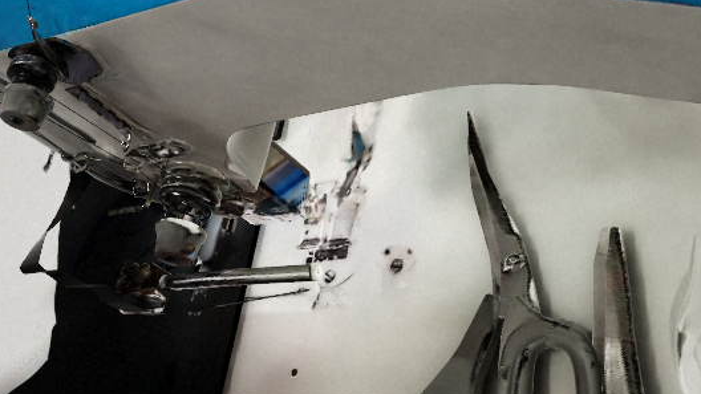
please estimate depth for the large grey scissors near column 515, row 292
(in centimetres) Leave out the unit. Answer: 33.9
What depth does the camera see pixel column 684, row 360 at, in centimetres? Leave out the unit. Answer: 29.9
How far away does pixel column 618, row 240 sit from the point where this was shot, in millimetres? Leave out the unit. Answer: 324
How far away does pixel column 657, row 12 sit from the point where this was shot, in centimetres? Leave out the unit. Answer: 15.7
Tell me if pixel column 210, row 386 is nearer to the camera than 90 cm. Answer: Yes
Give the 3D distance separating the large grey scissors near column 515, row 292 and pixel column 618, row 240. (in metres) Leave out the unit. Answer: 0.045
